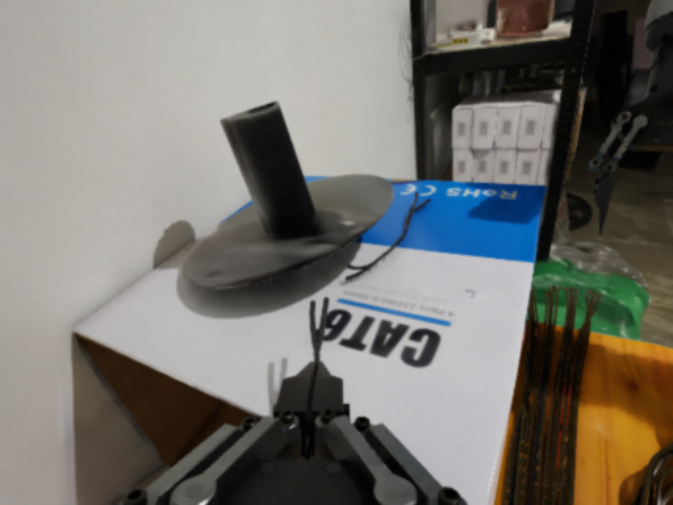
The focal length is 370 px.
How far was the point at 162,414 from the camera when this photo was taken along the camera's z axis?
0.45 meters

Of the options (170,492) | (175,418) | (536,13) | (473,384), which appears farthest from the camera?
(536,13)

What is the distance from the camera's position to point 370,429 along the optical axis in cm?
12.2

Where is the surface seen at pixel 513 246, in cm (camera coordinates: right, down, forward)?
(16.4, -0.5, 34.7)

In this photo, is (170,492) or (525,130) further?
(525,130)

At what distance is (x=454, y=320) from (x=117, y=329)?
0.29m

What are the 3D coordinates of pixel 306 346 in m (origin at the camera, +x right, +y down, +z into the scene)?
(-0.022, 0.071, 0.281)

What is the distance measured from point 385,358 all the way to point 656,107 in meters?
0.35

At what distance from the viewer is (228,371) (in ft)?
0.89

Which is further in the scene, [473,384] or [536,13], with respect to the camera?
[536,13]

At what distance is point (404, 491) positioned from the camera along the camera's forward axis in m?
0.10

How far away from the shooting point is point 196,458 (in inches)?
4.26

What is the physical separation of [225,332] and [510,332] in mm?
219

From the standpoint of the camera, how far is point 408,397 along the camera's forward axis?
0.23 metres

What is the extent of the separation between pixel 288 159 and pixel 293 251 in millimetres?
92

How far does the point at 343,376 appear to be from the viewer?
0.25 m

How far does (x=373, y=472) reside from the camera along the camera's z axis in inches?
4.04
